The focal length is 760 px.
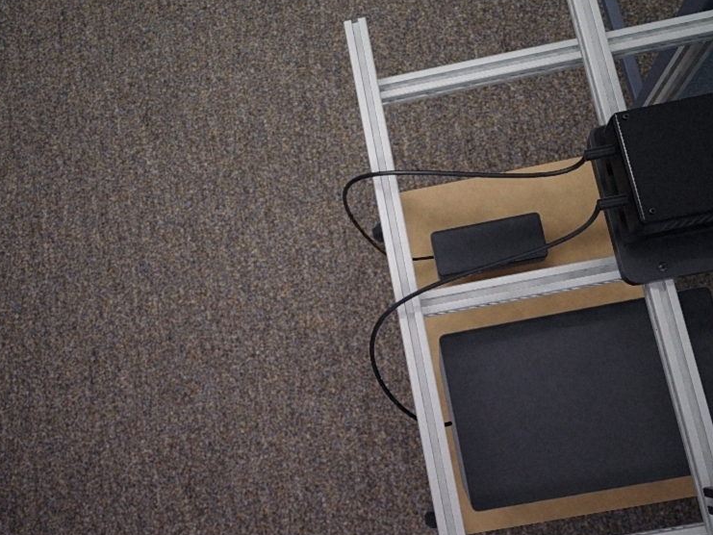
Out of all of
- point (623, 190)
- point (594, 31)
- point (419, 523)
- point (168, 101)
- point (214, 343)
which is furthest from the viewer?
point (168, 101)

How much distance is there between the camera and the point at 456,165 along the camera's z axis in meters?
1.20

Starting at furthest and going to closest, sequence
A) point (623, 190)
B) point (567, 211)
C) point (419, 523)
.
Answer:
point (419, 523) > point (567, 211) > point (623, 190)

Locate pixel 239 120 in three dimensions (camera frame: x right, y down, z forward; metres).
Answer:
(-0.192, -0.240, 1.251)

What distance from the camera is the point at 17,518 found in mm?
1151

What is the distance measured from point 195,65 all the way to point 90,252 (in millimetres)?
355

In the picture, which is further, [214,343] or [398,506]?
[214,343]

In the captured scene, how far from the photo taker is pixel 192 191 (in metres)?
1.23

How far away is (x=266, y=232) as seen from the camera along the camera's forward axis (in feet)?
3.95

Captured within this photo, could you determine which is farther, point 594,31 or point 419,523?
point 419,523

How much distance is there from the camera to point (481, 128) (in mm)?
1204

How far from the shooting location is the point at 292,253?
1193mm

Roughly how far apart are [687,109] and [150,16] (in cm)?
100.8

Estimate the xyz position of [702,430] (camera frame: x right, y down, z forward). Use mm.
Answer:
(264, 124, 582)

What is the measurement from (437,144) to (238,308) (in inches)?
15.90

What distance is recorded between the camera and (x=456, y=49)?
1237 millimetres

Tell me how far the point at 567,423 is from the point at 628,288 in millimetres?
344

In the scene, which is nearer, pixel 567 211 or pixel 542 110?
pixel 567 211

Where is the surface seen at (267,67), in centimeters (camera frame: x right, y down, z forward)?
(-14.7, -33.1, 126.6)

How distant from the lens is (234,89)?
4.146 feet

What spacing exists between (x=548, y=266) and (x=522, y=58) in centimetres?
35.7

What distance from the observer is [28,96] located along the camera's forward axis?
1302mm

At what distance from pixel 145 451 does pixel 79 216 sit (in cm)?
39.6
